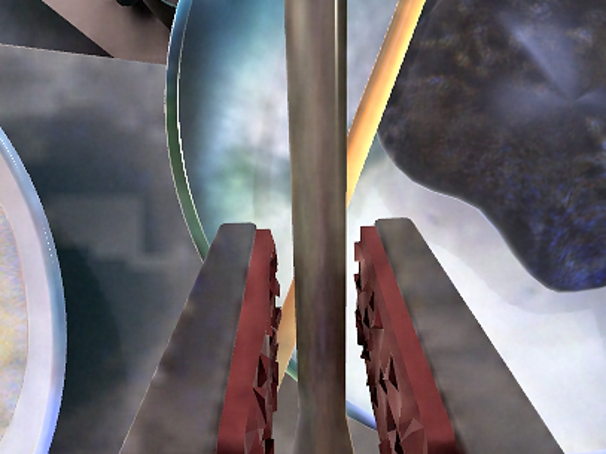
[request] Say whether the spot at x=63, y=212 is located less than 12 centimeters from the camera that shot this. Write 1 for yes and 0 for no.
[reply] 0
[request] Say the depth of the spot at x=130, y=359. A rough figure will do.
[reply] 24 centimeters.
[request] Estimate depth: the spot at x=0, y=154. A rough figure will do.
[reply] The depth is 16 centimeters.
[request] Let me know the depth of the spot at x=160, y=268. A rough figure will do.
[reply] I'd estimate 24 centimeters.
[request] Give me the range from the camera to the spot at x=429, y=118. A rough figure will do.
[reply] The spot at x=429, y=118 sits about 18 centimeters away.
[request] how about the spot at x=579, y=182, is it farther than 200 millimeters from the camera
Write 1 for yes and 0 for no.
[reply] 0
